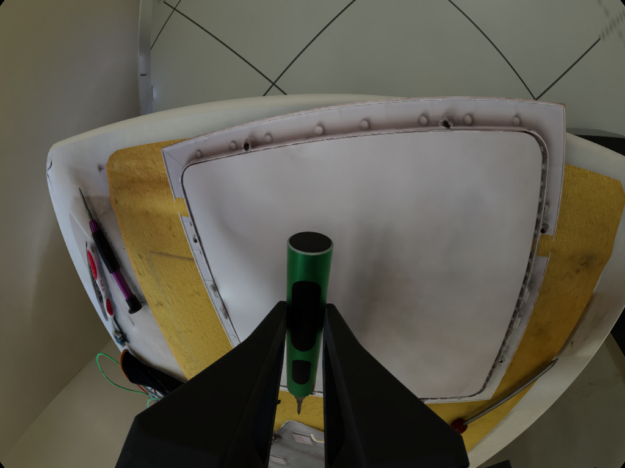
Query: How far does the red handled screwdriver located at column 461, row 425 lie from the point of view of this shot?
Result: Looks like 6.7 inches.
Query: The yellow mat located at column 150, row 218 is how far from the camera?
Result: The yellow mat located at column 150, row 218 sits about 6.6 inches away.
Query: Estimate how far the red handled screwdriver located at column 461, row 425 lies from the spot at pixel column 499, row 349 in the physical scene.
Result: Around 4.1 inches, point to point.
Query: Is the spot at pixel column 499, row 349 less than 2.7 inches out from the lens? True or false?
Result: False
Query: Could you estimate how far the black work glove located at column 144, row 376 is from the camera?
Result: Estimated at 11.9 inches.
